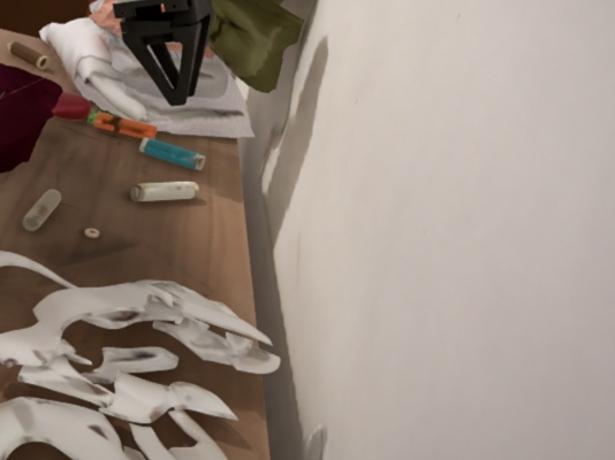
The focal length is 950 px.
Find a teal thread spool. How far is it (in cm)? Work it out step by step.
Pixel: (189, 161)
Edges: (140, 143), (203, 163)
Size in the image = √((203 - 140)² + (163 - 143)²) = 66 px
Real size ≈ 6.1 cm
Depth = focal length × real size / size in the image = 950 × 6.1 / 66 = 87.8 cm
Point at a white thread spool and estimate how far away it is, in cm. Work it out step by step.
Pixel: (145, 190)
Edges: (130, 192), (199, 190)
Size in the image = √((199 - 130)² + (192 - 190)²) = 69 px
Real size ≈ 6.1 cm
Depth = focal length × real size / size in the image = 950 × 6.1 / 69 = 84.0 cm
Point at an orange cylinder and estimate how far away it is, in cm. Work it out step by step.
Pixel: (111, 122)
Edges: (95, 119), (155, 133)
Size in the image = √((155 - 95)² + (133 - 119)²) = 62 px
Real size ≈ 5.8 cm
Depth = focal length × real size / size in the image = 950 × 5.8 / 62 = 88.9 cm
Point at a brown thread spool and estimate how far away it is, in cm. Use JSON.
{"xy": [37, 58], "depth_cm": 102.3}
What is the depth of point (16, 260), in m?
0.574
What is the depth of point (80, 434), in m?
0.457
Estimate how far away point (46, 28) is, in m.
1.129
